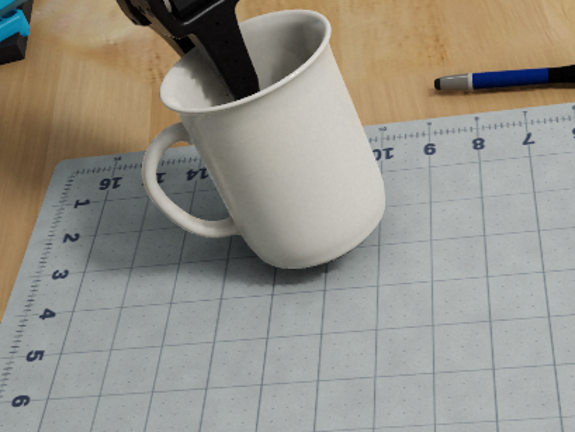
Operator: Range to the pen at pixel <457, 82>?
Robot: 55.2 centimeters from the camera.
Operator: How far away from the viewer does the white mug at pixel <293, 147> sit?
Robot: I'd say 43.2 centimeters.
Operator: distance from camera to the point at <259, 203>?
Robot: It's 45.0 centimeters away.
Operator: the point at <429, 68> further from lens than the point at <204, 103>
Robot: yes
Operator: What's the z-distance of the point at <563, 6> from the camera?
Robot: The camera is 59.2 centimeters from the point at <563, 6>.
Operator: Distance of the point at <35, 331> from the lens?
Robot: The camera is 50.4 centimeters from the point at <35, 331>.
Operator: Please give distance of the pen at pixel <457, 82> from the point at <563, 6>.
Robot: Close to 9.4 centimeters.
